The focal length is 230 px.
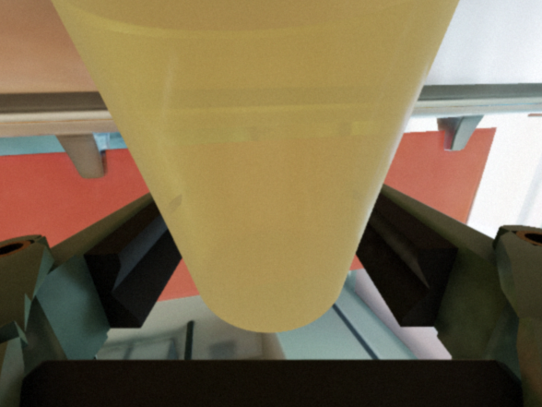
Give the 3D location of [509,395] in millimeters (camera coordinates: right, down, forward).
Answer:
(22, 18, 22)

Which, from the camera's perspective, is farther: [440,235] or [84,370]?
[440,235]

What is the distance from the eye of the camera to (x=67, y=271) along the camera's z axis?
4.4 cm

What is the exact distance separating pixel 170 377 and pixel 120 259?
33 mm

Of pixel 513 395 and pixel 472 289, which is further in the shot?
pixel 472 289

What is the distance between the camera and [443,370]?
0.025 meters

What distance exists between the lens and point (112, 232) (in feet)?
0.186

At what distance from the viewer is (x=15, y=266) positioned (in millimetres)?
35

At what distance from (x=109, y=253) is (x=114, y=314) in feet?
0.056

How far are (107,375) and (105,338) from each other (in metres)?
0.039

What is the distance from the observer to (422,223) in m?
0.058

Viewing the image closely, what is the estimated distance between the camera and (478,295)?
44 millimetres

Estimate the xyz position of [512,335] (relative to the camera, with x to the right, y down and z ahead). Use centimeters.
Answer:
(3.9, 2.2, 4.0)

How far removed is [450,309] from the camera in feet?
0.165

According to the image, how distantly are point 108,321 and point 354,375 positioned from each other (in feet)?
0.190

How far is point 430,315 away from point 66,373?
0.066 m

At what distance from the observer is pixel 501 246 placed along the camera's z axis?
39mm

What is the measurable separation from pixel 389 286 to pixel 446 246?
0.76 inches

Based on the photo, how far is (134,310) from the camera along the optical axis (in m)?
0.054

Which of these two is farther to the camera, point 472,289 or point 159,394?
point 472,289

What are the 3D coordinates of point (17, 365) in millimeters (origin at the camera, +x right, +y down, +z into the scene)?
(-26, 17, 23)
